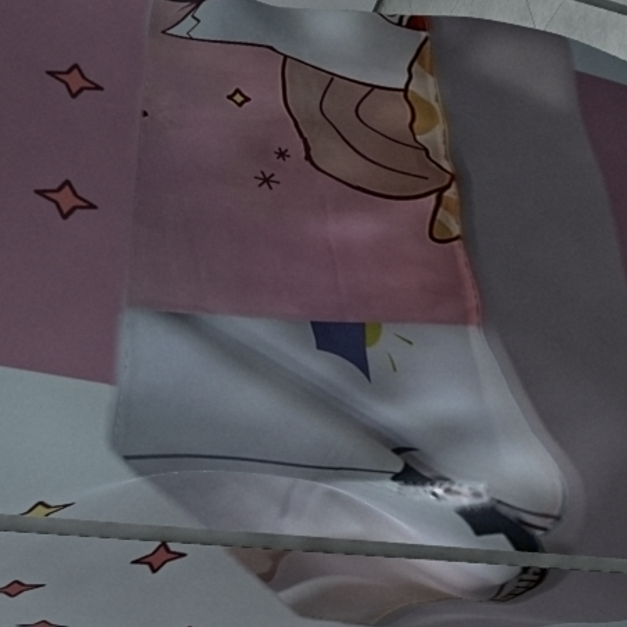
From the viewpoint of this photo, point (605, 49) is 240 cm away.
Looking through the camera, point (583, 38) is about 251 cm away.
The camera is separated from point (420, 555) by 100 cm.
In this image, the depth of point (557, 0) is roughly 267 cm.
